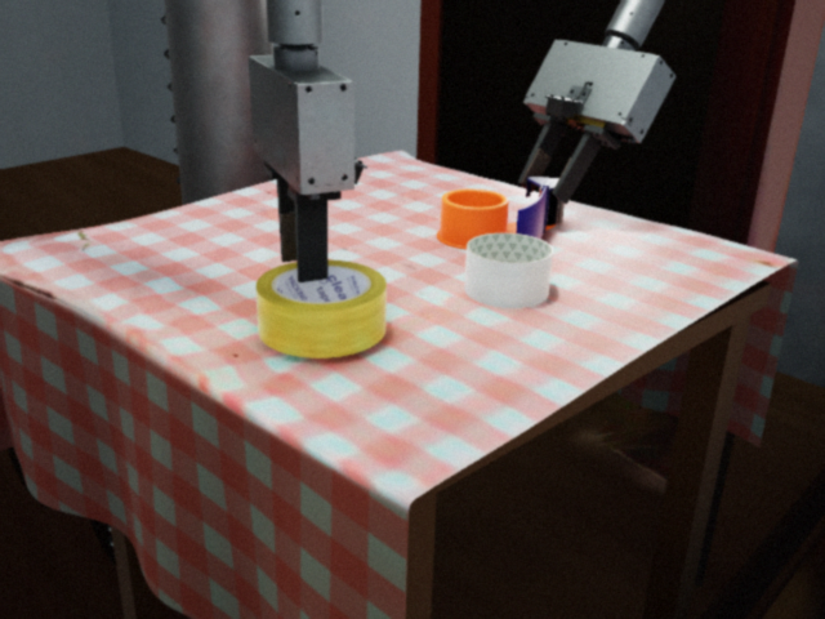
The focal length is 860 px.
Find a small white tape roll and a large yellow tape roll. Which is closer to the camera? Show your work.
Small white tape roll: pixel (499, 284), depth ≈ 77.9 cm
Large yellow tape roll: pixel (297, 323), depth ≈ 68.0 cm
Compare the depths: 68.0 < 77.9
Closer: large yellow tape roll
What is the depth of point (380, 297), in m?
0.705
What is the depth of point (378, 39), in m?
2.562
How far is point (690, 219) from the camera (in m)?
1.879
